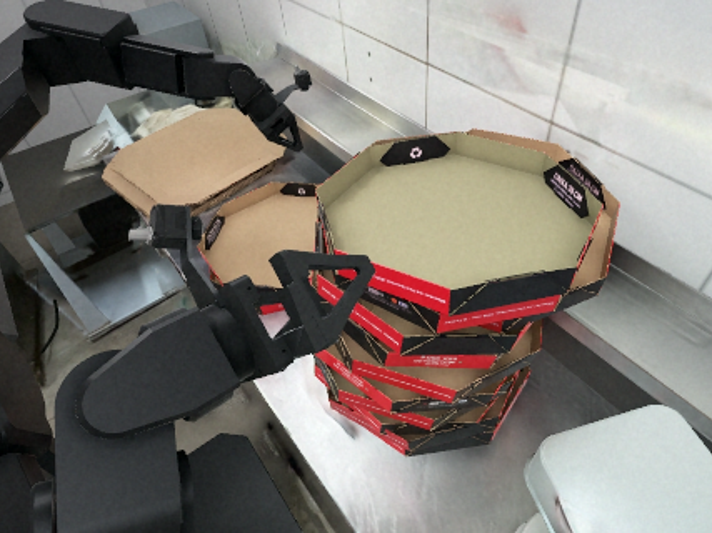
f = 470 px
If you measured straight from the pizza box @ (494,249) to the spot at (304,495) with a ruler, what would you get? 1356mm.
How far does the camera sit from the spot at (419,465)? 789mm.
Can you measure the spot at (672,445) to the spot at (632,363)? 199mm.
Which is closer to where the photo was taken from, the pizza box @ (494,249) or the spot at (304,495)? The pizza box @ (494,249).
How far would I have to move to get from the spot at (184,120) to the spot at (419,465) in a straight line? 1319mm.
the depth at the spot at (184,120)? 1586mm.
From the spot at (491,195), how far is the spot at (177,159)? 1059mm.
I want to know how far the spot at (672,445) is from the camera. 519mm.
